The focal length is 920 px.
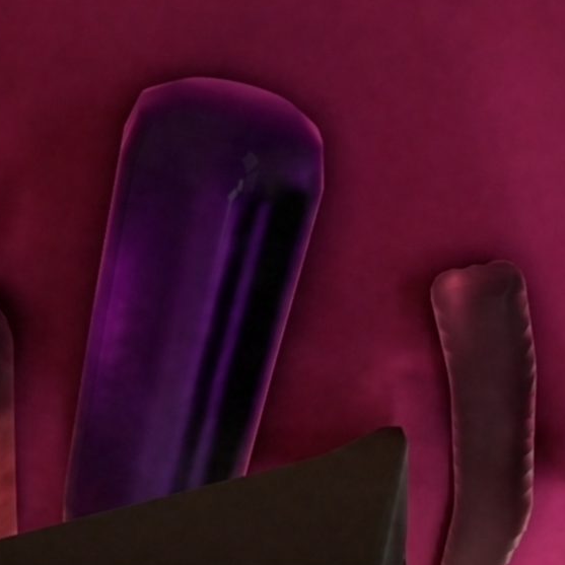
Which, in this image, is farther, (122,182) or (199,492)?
(122,182)

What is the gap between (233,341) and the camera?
0.301 ft

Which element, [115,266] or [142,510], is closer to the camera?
[142,510]

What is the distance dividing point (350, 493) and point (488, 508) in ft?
0.204

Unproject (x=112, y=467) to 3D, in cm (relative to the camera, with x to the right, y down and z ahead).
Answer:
(-1.8, 1.9, 9.9)

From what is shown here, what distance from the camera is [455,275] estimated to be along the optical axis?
99mm

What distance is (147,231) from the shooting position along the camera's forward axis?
0.282 feet

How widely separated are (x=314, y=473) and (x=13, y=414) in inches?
2.31

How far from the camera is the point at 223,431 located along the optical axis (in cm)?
9.8

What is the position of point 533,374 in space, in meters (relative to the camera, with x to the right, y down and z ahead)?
(0.029, 0.011, 0.104)

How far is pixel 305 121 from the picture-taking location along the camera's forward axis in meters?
0.088

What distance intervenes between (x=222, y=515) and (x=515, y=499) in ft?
0.235

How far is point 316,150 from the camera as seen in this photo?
0.086 m

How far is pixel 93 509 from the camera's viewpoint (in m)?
0.103

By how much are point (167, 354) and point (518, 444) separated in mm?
44

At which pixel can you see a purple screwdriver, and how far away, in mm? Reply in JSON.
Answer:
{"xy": [200, 252], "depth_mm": 84}

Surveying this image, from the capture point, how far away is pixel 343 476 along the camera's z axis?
0.206 ft
